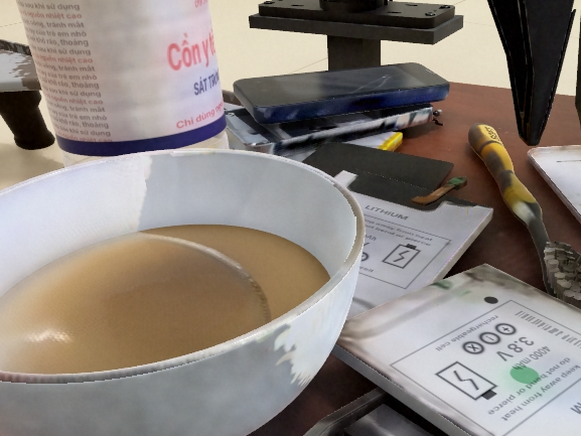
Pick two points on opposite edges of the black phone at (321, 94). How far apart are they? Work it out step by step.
True size: about 11.8 cm
Edges: (241, 103), (448, 82)
Size in the image = sqrt((448 - 241)^2 + (103 - 82)^2) = 208 px
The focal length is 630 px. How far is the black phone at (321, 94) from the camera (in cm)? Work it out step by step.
Depth = focal length * true size / size in the image = 630 * 11.8 / 208 = 35.7 cm
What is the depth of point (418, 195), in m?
0.274
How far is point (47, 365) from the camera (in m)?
0.153
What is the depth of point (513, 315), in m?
0.194
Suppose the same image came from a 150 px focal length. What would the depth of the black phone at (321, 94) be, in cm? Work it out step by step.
Depth = focal length * true size / size in the image = 150 * 11.8 / 208 = 8.5 cm
